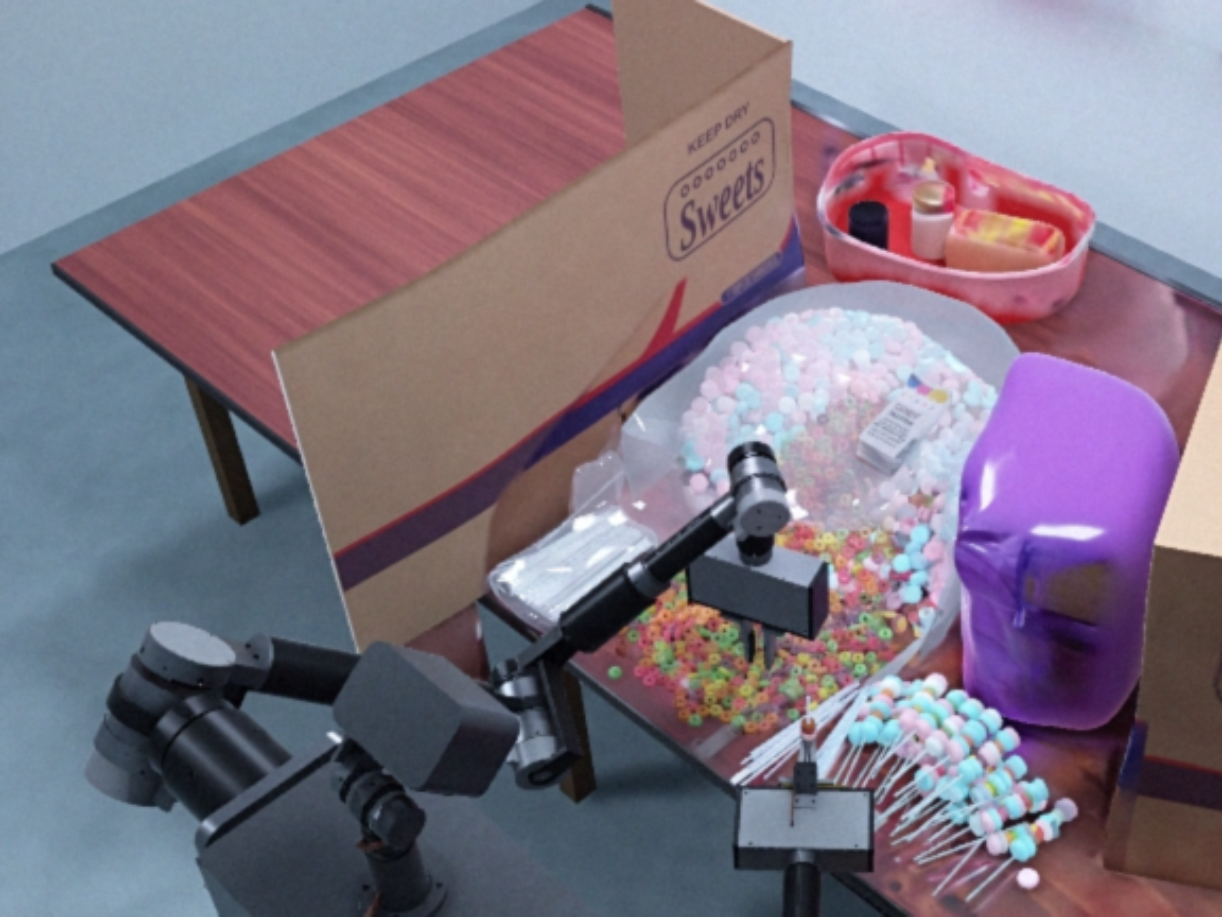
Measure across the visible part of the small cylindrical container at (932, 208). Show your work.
Actual size ≈ 12.7 cm
Edges: (931, 258), (934, 180)
Size in the image = √((934 − 931)² + (258 − 180)²) = 78 px
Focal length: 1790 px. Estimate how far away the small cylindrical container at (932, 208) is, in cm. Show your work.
Depth = focal length × actual size ÷ size in the image = 1790 × 12.7 ÷ 78 = 291.4 cm
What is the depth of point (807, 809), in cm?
196.7
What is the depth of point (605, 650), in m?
2.325
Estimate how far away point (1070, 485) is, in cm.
202.7
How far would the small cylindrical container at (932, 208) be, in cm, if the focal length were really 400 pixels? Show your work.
Depth = focal length × actual size ÷ size in the image = 400 × 12.7 ÷ 78 = 65.1 cm
